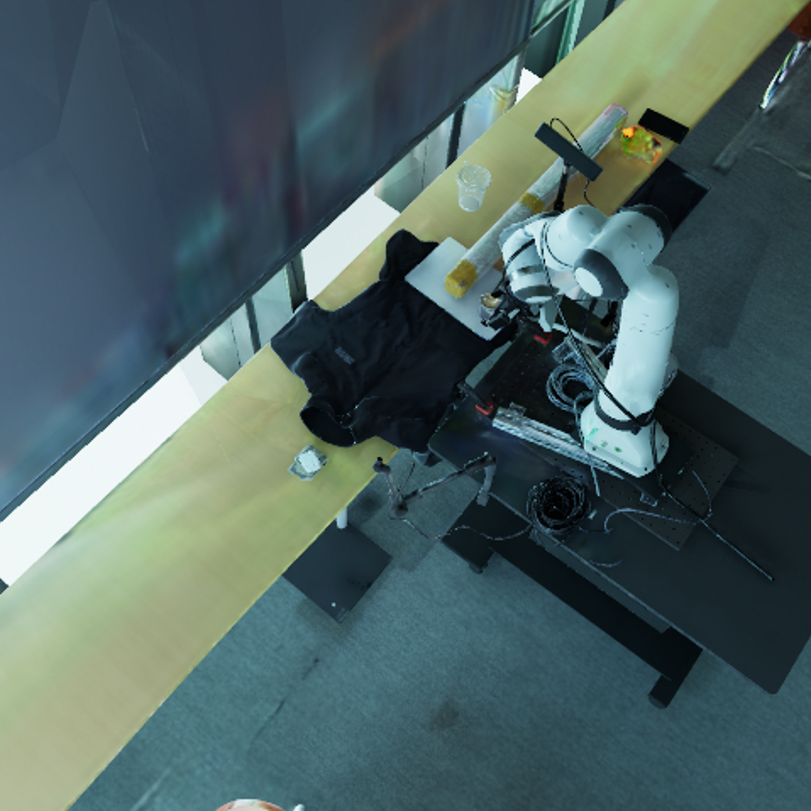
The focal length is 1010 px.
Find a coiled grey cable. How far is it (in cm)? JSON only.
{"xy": [576, 407], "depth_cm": 255.3}
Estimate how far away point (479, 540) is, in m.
3.090
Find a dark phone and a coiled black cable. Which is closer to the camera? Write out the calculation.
Dark phone: pixel (671, 126), depth ≈ 308.7 cm
Coiled black cable: pixel (540, 486), depth ≈ 247.0 cm
Compare the depths: 247.0 < 308.7
Closer to the camera: coiled black cable
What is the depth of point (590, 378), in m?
2.603
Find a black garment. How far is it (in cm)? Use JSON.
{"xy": [368, 356], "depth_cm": 264.3}
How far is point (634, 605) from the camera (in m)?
2.966
